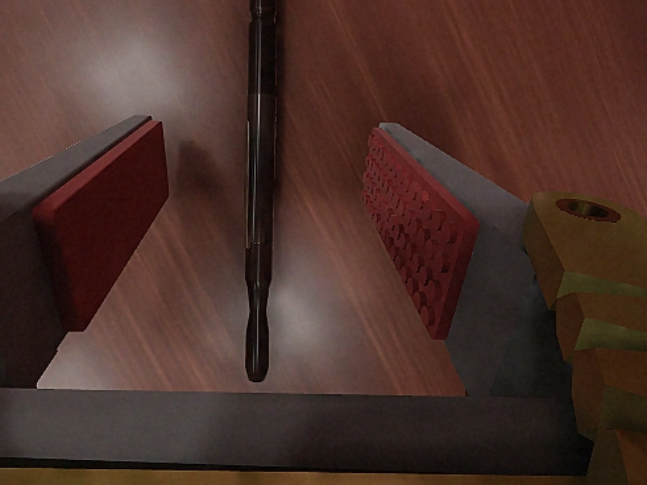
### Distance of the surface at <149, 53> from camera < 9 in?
yes

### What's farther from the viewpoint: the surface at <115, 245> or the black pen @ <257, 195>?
the black pen @ <257, 195>

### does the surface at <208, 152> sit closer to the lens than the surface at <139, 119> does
no

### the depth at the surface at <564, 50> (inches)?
5.1 in

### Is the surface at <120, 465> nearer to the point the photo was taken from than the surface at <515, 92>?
yes

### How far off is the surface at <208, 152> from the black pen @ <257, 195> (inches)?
0.9 in

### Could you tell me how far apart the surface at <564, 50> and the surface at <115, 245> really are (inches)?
5.6 in

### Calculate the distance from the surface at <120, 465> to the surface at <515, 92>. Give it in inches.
5.6 in

